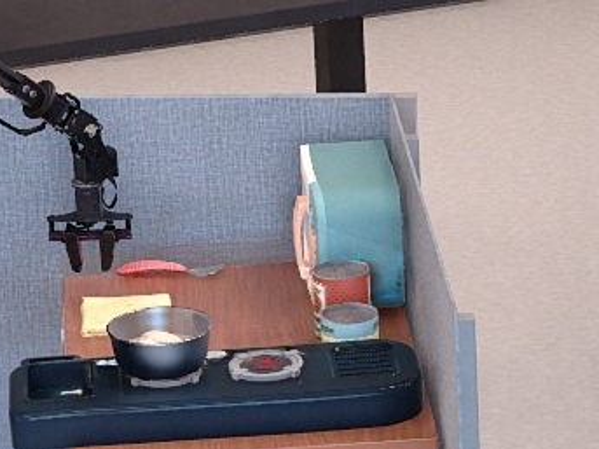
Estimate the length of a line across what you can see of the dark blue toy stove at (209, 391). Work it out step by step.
Real size ≈ 45.1 cm
Edges: (8, 406), (422, 377)
Size in the image = √((422 − 8)² + (406 − 377)²) = 415 px
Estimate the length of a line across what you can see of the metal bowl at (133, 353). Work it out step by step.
Real size ≈ 10.7 cm
Edges: (112, 343), (209, 343)
Size in the image = 209 − 112 = 97 px
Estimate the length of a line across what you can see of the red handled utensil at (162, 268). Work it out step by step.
Real size ≈ 12.2 cm
Edges: (120, 268), (221, 268)
Size in the image = 221 − 120 = 101 px
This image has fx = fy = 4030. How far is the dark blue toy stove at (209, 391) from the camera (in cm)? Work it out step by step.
Distance from the camera = focal length × real size ÷ size in the image = 4030 × 45.1 ÷ 415 = 438.0 cm
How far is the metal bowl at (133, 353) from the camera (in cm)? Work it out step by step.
Distance from the camera = focal length × real size ÷ size in the image = 4030 × 10.7 ÷ 97 = 444.5 cm
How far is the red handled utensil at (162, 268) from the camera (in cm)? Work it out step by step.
Distance from the camera = focal length × real size ÷ size in the image = 4030 × 12.2 ÷ 101 = 486.8 cm
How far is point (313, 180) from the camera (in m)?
4.696
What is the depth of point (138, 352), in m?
4.395
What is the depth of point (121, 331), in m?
4.474
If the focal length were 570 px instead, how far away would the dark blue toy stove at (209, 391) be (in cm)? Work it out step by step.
Distance from the camera = focal length × real size ÷ size in the image = 570 × 45.1 ÷ 415 = 61.9 cm
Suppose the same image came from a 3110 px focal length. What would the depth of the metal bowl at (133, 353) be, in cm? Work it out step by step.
Distance from the camera = focal length × real size ÷ size in the image = 3110 × 10.7 ÷ 97 = 343.1 cm
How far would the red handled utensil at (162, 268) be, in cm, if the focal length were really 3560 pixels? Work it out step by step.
Distance from the camera = focal length × real size ÷ size in the image = 3560 × 12.2 ÷ 101 = 430.0 cm
